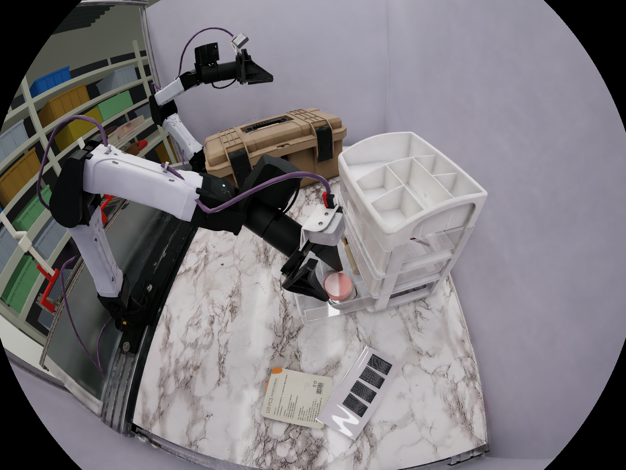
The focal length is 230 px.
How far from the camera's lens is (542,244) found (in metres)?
0.193

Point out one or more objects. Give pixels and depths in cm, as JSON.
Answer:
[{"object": "pink round compact", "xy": [343, 284], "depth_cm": 42.8}, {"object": "white makeup organizer", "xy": [395, 177], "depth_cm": 32.6}, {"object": "pale yellow packet", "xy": [284, 400], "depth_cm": 31.8}]

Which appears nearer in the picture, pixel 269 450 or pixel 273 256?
pixel 269 450

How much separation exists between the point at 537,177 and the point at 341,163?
0.338 meters

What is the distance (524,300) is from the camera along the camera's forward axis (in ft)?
0.724

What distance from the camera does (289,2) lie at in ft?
1.863

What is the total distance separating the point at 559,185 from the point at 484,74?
0.781 ft

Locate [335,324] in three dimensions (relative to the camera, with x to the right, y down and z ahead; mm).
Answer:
(45, 177, 424)

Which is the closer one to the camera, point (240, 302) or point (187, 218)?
point (187, 218)

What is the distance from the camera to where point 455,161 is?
421 mm

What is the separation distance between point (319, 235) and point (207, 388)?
369 millimetres

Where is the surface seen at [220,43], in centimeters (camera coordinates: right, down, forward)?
(-40.4, -83.3, 68.3)

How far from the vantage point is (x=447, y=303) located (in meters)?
0.419

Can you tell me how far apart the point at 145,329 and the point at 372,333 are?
54.2cm

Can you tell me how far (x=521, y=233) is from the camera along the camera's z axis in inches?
9.28

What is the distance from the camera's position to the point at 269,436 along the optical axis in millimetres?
275

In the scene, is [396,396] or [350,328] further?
[350,328]

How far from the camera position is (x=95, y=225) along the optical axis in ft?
0.824
